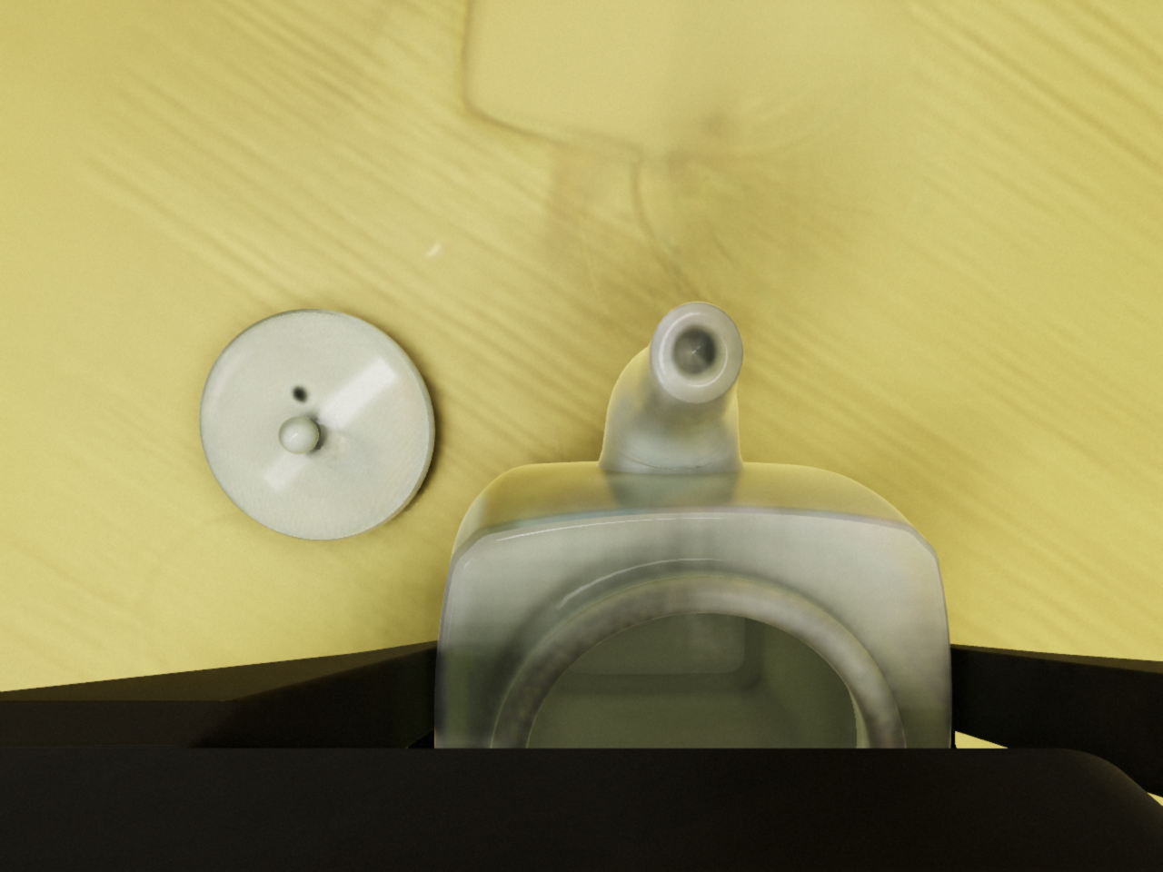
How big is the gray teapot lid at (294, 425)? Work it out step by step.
Actual size ≈ 5.5 cm
Endpoints: (199, 425), (434, 425)
Size in the image = 434 - 199 = 235 px
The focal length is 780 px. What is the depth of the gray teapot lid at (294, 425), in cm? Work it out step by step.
Depth = focal length · actual size / size in the image = 780 · 5.5 / 235 = 18.3 cm
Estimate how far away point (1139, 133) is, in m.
0.183
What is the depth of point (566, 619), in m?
0.089
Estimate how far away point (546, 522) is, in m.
0.090
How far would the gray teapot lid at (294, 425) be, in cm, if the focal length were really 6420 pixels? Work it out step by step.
Depth = focal length · actual size / size in the image = 6420 · 5.5 / 235 = 150.3 cm
